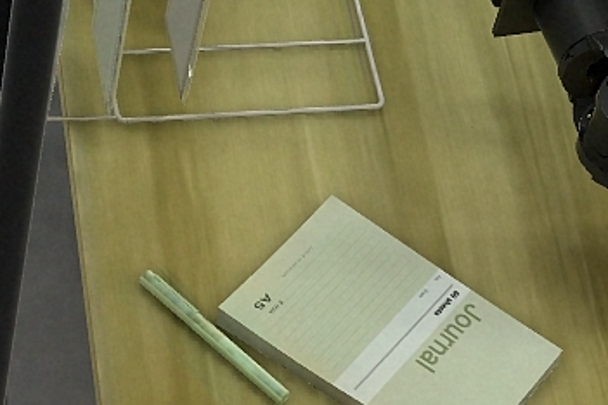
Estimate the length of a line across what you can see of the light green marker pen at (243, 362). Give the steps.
True span ~ 8.7 cm
Edges: (195, 321), (285, 399)
Span in pixels = sqrt((285 - 195)**2 + (399 - 321)**2) = 119 px
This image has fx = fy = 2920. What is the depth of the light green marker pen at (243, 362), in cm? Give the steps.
Distance from the camera = focal length * true span / span in pixels = 2920 * 8.7 / 119 = 213.5 cm
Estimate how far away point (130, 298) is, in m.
2.118
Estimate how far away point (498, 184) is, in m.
2.208
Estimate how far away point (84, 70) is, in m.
2.255
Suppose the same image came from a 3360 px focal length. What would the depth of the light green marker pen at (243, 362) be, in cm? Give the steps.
Distance from the camera = focal length * true span / span in pixels = 3360 * 8.7 / 119 = 245.6 cm
